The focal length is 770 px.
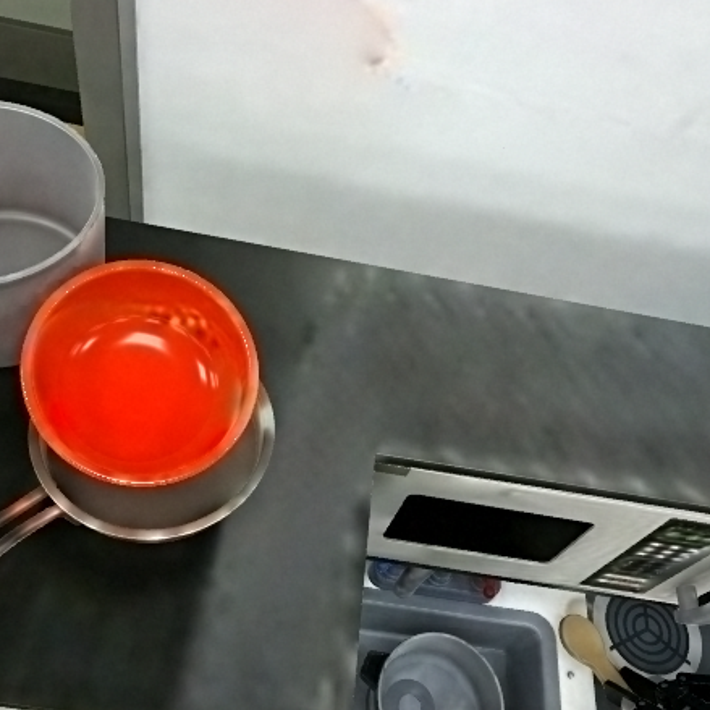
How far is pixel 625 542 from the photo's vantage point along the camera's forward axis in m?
0.510

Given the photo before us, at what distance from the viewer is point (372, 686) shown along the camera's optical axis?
0.732 m

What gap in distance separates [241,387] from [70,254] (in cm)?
10.9

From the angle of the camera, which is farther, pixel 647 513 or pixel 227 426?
pixel 647 513

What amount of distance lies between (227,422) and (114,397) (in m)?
0.063

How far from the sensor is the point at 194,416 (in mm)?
418

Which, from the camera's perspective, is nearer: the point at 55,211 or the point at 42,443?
the point at 42,443

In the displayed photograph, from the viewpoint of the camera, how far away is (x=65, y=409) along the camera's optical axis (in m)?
0.393

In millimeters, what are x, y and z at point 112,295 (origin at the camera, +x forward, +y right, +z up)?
(405, -129, 32)

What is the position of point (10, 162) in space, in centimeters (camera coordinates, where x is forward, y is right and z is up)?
(44.5, -20.2, 11.3)

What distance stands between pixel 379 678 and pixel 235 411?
0.441 metres

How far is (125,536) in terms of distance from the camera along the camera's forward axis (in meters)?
0.359

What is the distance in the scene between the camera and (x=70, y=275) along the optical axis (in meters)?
0.386

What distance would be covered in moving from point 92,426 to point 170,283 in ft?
0.280

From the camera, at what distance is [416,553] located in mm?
559

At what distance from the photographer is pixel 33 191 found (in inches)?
18.17

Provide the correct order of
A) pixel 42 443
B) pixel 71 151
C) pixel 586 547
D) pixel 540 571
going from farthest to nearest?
pixel 540 571 > pixel 586 547 > pixel 71 151 > pixel 42 443
